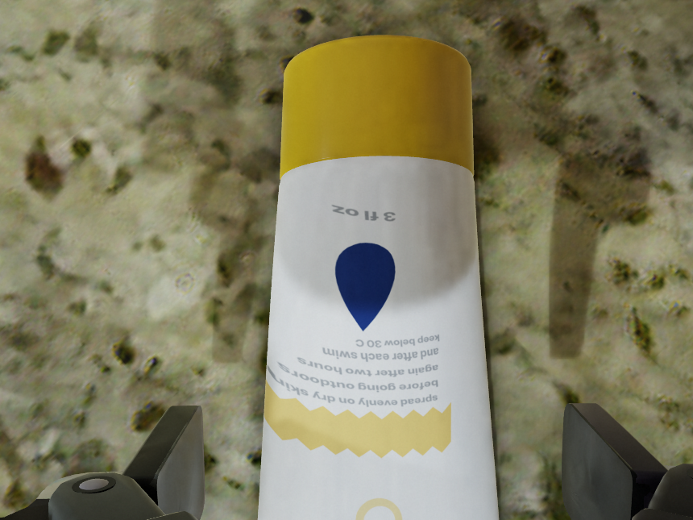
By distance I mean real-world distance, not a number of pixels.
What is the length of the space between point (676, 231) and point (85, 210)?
14.4 cm

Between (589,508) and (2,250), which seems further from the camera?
(2,250)

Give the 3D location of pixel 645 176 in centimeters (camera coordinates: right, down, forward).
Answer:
(7.4, -2.0, 18.3)

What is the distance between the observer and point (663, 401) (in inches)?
6.80

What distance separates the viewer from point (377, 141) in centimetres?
15.0

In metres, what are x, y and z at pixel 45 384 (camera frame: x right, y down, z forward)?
(-0.070, 0.029, 0.172)

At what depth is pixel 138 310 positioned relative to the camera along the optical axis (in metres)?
0.176

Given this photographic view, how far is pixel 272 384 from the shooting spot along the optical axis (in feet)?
0.515

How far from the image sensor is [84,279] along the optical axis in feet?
0.582

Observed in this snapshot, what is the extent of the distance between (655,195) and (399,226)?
0.073 meters

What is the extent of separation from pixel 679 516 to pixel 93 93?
0.161 metres

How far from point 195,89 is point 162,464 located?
10.4 cm

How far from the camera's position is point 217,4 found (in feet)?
0.628

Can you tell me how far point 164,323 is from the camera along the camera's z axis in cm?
17.5

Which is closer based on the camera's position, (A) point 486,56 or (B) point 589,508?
(B) point 589,508

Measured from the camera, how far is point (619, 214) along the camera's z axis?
0.181 m

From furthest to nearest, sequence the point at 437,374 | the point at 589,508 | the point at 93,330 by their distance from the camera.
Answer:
the point at 93,330, the point at 437,374, the point at 589,508
